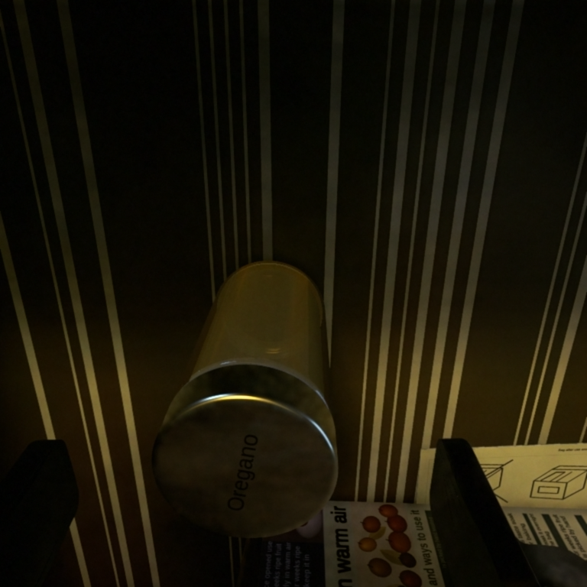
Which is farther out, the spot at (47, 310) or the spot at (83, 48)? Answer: The spot at (47, 310)
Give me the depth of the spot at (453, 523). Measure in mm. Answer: 100 mm
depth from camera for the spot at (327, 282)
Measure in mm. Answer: 194 mm
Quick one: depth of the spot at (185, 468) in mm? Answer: 114 mm
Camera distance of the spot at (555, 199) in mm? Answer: 178 mm
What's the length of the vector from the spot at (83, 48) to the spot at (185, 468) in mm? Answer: 139 mm
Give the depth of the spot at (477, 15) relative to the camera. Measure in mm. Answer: 156 mm
